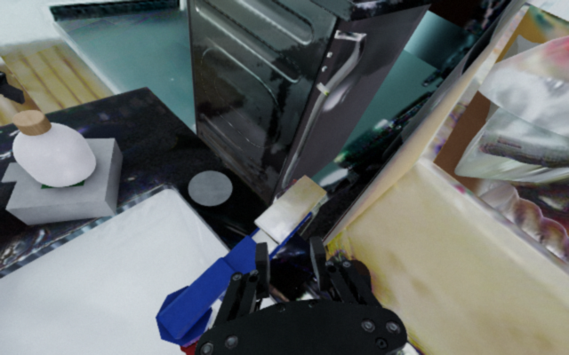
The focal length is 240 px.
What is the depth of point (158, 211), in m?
0.470
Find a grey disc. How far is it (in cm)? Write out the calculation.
Pixel: (209, 194)
Opposite edges: (188, 188), (232, 188)
Apparent size = 232 - 188 = 44 px
Physical size ≈ 7.4 cm
Distance from the camera = focal length * physical size / apparent size = 240 * 7.4 / 44 = 40.4 cm
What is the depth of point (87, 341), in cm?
39.5
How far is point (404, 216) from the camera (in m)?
0.255
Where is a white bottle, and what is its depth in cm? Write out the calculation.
Pixel: (72, 160)
Opposite edges: (46, 132), (63, 186)
Apparent size = sqrt((63 - 46)^2 + (186 - 132)^2) = 57 px
Physical size ≈ 8.1 cm
Distance from the camera = focal length * physical size / apparent size = 240 * 8.1 / 57 = 34.1 cm
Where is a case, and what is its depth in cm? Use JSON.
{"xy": [92, 194], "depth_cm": 35.1}
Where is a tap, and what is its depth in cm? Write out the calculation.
Pixel: (297, 205)
Opposite edges: (273, 201), (298, 223)
Apparent size = sqrt((298 - 273)^2 + (223 - 201)^2) = 33 px
Physical size ≈ 3.9 cm
Distance from the camera = focal length * physical size / apparent size = 240 * 3.9 / 33 = 28.4 cm
